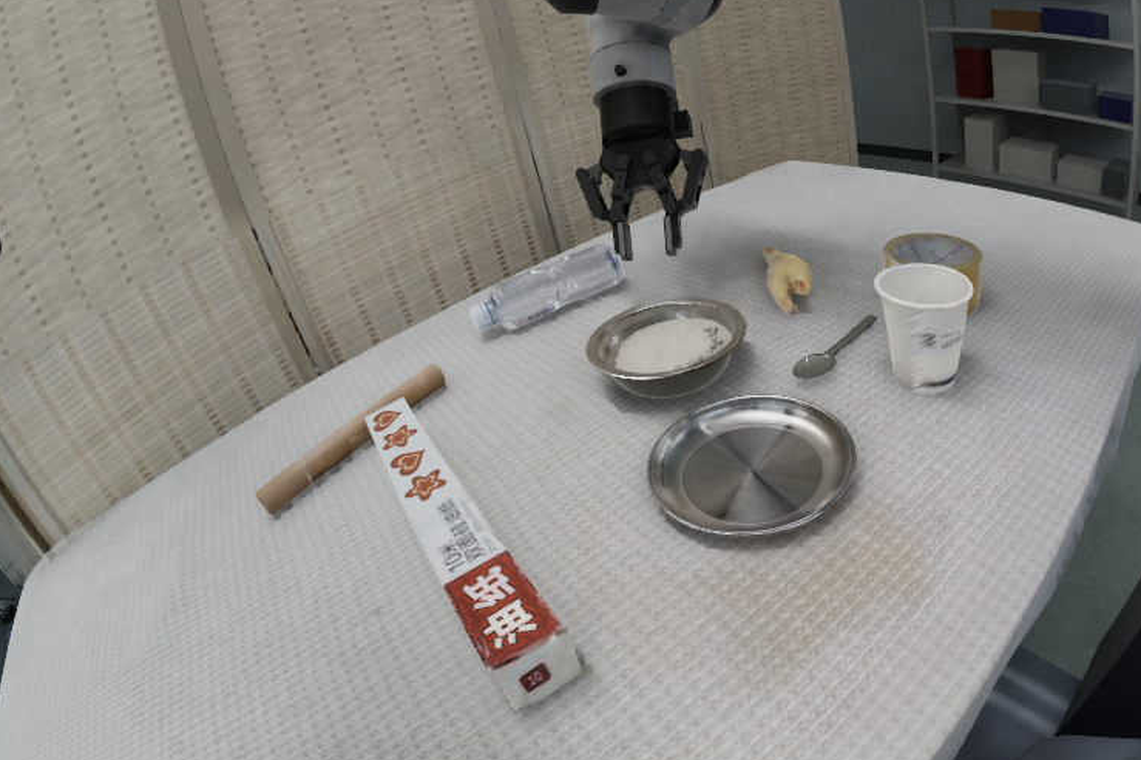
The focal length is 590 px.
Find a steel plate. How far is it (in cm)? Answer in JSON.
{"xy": [715, 471], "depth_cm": 40.0}
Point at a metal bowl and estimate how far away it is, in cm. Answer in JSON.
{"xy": [641, 385], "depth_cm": 46.5}
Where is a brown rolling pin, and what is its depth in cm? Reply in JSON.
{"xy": [286, 481], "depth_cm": 47.2}
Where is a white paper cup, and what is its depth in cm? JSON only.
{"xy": [920, 312], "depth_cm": 37.2}
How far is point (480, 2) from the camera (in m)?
0.758
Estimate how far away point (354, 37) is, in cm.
65.0
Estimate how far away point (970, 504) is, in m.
0.321
